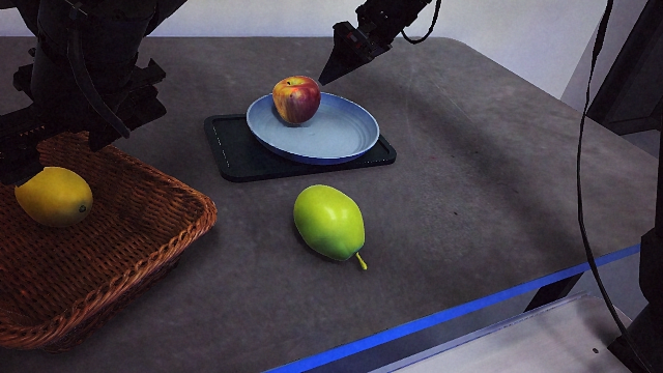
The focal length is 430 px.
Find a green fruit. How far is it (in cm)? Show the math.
Position in the image: (341, 231)
Endpoints: (294, 209), (364, 234)
Apparent span = sqrt((364 - 294)^2 + (234 - 209)^2) = 74 px
Actual span: about 7.9 cm
Distance = focal length * actual span / apparent span = 430 * 7.9 / 74 = 45.9 cm
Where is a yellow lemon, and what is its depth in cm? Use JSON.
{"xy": [69, 200], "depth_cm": 40.4}
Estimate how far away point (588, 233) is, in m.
0.59
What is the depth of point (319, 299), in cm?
43.0
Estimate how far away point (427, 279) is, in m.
0.47
